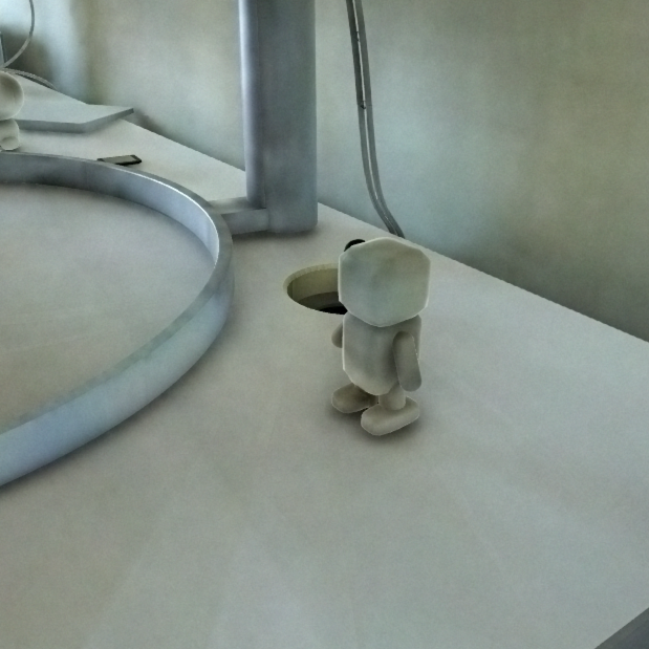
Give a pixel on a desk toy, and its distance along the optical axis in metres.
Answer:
[385,363], 0.277 metres

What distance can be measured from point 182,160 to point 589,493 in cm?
47.4

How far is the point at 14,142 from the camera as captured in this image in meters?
0.66

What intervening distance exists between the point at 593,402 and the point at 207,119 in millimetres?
492

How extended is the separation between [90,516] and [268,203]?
10.61 inches

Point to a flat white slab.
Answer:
(38,113)

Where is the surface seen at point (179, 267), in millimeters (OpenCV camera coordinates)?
(-81, -32, 431)

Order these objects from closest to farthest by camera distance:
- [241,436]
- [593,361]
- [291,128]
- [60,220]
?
[241,436]
[593,361]
[291,128]
[60,220]

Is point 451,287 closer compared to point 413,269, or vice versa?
point 413,269

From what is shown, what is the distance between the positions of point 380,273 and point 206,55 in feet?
1.59

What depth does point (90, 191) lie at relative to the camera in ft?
1.82

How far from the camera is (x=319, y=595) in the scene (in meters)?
0.22

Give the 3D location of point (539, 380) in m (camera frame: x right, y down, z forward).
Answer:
(0.090, 0.023, 0.330)

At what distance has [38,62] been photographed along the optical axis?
1.03 m

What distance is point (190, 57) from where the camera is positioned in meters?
0.70

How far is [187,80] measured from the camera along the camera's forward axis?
71.2 cm

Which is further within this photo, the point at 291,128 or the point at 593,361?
the point at 291,128

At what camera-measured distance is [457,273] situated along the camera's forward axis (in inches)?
17.11

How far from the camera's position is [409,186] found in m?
0.51
